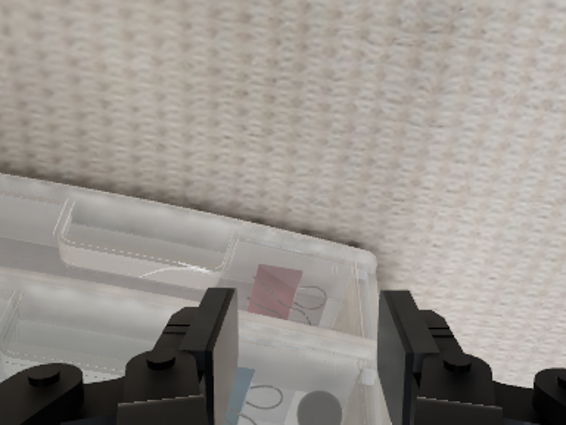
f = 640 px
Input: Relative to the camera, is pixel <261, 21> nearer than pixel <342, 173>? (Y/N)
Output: Y
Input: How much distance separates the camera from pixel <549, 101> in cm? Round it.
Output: 26
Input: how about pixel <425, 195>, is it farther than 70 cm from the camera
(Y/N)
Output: N
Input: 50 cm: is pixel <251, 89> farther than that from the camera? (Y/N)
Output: N
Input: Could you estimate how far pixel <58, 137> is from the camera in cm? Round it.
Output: 28
